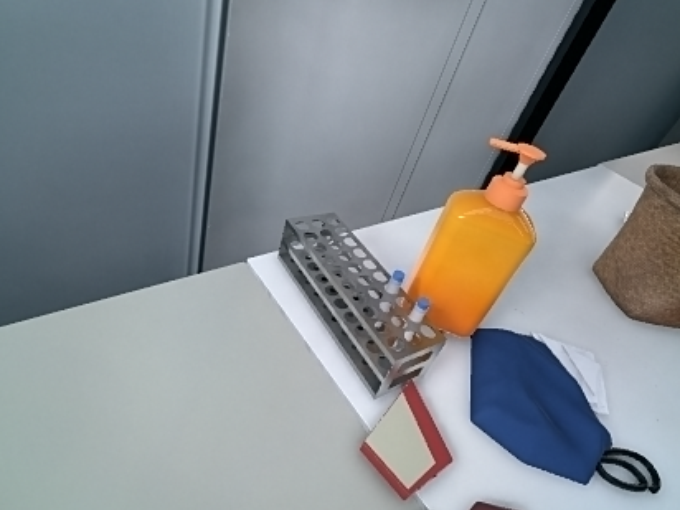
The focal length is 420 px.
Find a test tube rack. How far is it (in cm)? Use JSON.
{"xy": [383, 339], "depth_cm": 49.0}
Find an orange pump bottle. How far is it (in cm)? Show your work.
Pixel: (484, 226)
Opposite edges: (444, 209), (522, 261)
Size in pixels = sqrt((522 - 444)**2 + (261 - 209)**2) = 94 px
Real size ~ 11.9 cm
Depth = focal length * real size / size in pixels = 420 * 11.9 / 94 = 53.2 cm
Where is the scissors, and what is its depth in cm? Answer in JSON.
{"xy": [657, 486], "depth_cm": 51.9}
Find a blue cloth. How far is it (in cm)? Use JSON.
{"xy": [519, 398], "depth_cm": 54.0}
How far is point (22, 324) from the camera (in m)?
0.47
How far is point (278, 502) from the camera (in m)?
0.40
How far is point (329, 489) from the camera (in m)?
0.43
